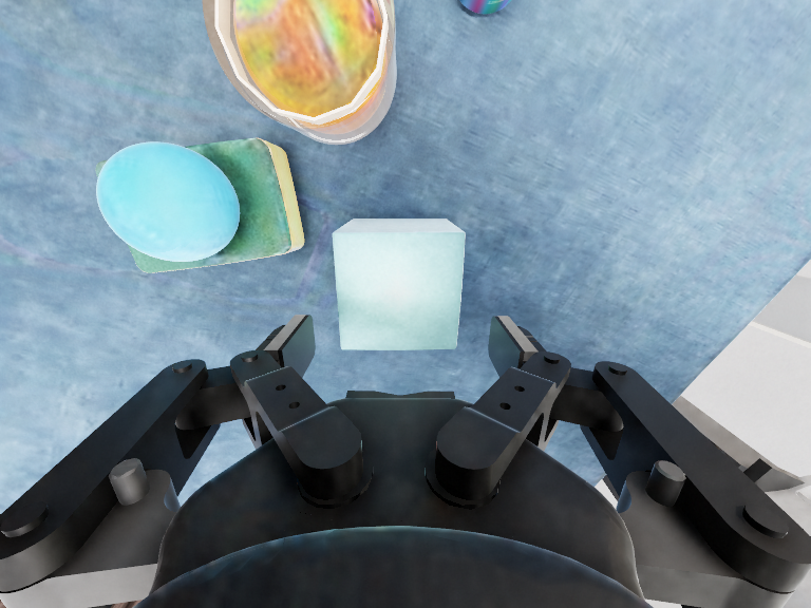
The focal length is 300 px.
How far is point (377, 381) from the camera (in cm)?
27.6
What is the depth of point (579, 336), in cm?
26.1
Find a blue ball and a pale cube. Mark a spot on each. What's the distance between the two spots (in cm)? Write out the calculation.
Blue ball: pixel (163, 207), depth ≈ 14.1 cm
Pale cube: pixel (396, 265), depth ≈ 16.8 cm
Difference in the image plane ≈ 11.0 cm
Depth difference = 16.8 - 14.1 = 2.7 cm
Total distance = sqrt(difference in the image plane^2 + depth difference^2) = sqrt(11.0^2 + 2.7^2) = 11.3 cm
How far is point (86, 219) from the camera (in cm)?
22.7
